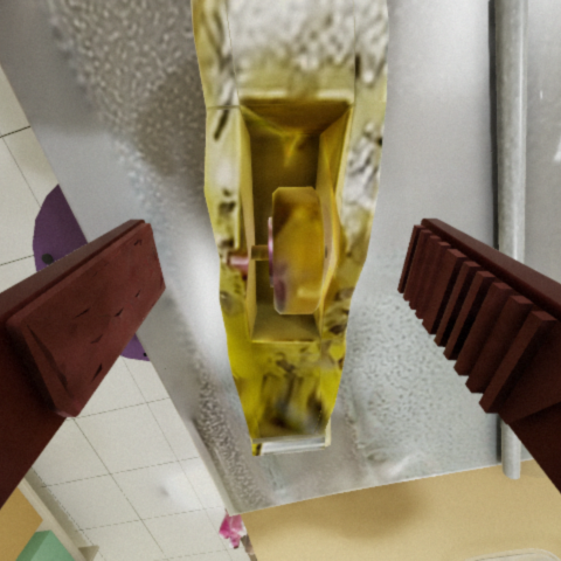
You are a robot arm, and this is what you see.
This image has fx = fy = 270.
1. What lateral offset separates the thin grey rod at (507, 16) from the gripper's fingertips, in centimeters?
right 8.6 centimeters
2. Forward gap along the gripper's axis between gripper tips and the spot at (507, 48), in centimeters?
7.0 centimeters
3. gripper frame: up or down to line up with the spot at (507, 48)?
up
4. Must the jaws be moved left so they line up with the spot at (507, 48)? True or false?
false
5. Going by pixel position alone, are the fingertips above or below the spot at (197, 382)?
above
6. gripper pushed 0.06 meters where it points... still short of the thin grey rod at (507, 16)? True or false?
true
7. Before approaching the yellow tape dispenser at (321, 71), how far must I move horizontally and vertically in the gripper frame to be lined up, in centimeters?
right 1.0 centimeters / up 4.5 centimeters
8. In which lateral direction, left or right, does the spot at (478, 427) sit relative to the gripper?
right
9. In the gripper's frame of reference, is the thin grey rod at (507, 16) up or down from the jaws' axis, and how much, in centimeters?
up 6.9 centimeters
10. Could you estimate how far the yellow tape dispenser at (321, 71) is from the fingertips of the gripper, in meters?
0.048 meters
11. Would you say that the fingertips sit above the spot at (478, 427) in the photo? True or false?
true
